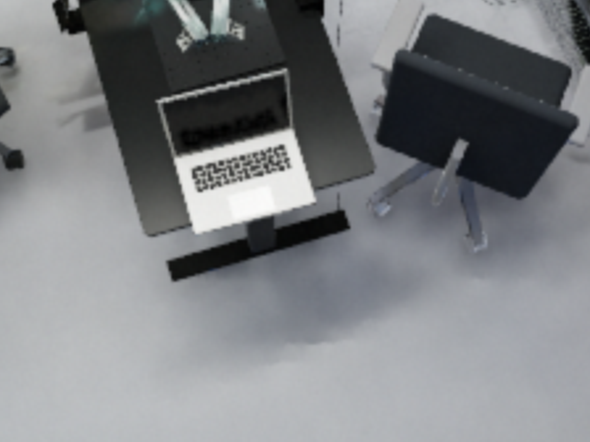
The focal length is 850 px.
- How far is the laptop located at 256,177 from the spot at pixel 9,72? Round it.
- About 4 feet.
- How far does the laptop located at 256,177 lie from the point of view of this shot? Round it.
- About 7 feet.
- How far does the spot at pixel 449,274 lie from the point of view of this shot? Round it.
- About 9 feet.
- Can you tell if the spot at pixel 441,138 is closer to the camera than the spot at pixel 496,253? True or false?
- True.
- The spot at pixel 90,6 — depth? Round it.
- About 8 feet.
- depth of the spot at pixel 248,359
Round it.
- About 9 feet.
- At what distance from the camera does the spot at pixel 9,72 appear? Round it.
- About 10 feet.
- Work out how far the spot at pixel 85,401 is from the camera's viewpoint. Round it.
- About 9 feet.
